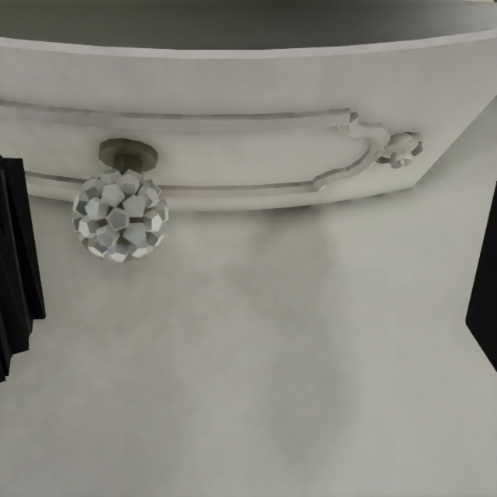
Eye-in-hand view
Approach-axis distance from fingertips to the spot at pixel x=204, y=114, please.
1.3 inches.
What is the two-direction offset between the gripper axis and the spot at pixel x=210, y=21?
Left by 0.3 inches; up by 1.3 inches.
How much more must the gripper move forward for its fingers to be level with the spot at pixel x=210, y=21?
0.9 inches.
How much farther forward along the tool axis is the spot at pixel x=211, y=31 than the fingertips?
0.8 inches.
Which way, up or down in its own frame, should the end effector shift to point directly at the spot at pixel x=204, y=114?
Up.
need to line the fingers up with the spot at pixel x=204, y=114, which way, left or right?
Left.
